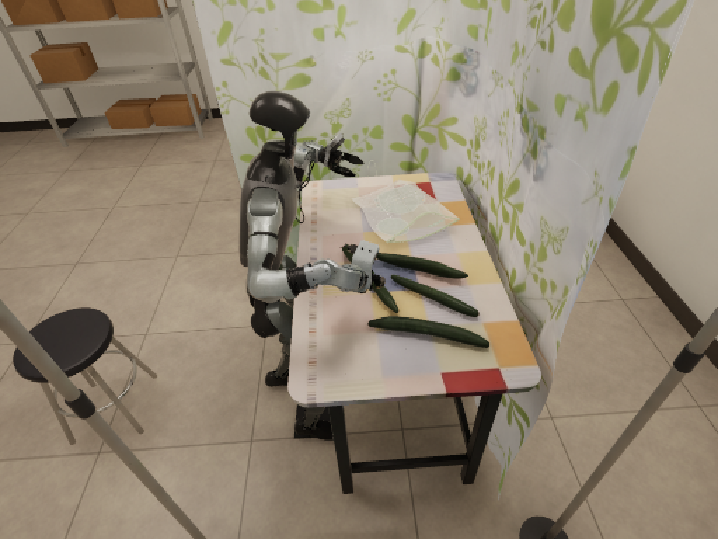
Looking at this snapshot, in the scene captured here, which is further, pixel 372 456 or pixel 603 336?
pixel 603 336

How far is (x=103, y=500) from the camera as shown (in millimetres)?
1559

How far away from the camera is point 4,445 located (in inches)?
68.20

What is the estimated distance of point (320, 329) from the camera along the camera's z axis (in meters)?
1.145

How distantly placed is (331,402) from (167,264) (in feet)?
6.272

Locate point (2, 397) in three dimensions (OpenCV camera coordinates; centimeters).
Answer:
(-157.8, 56.7, 190.0)

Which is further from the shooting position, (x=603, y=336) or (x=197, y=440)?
(x=603, y=336)

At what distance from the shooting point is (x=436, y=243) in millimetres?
1393

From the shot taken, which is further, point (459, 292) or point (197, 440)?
point (197, 440)

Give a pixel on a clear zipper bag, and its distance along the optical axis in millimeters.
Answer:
[412,209], 1384 millimeters

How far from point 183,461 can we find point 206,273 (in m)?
1.099

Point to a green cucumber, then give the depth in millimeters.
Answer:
(408,263), 1280 millimeters

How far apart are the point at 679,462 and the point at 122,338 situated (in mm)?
2431

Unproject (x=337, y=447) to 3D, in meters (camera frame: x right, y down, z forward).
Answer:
(-0.066, 0.535, 1.295)

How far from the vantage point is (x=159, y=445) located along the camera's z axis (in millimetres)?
1705

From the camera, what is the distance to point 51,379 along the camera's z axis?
0.651 meters

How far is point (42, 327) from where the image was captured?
62.03 inches

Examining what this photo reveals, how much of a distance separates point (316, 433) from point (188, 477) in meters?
0.496

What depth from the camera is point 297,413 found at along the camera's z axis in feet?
5.819
